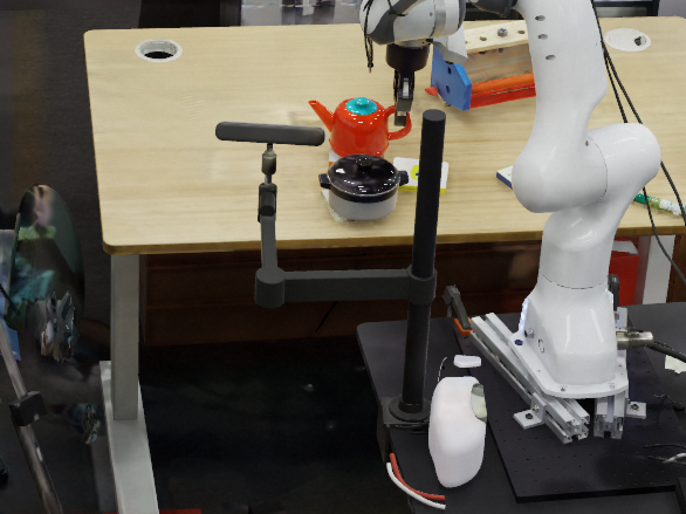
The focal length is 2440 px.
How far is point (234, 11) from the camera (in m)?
5.119
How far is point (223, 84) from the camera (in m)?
4.667
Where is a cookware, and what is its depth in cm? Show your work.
Position in the image: (349, 170)
Edge pixels: (326, 175), (400, 175)
Apparent size = 400 − 326 = 74 px
True size ≈ 12.8 cm
Distance = focal length × true size ÷ apparent size = 2440 × 12.8 ÷ 74 = 422.1 cm
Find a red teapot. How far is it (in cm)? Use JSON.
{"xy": [362, 141], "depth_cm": 438.3}
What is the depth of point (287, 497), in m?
4.866
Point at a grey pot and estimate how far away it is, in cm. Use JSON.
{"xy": [354, 205], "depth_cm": 423.8}
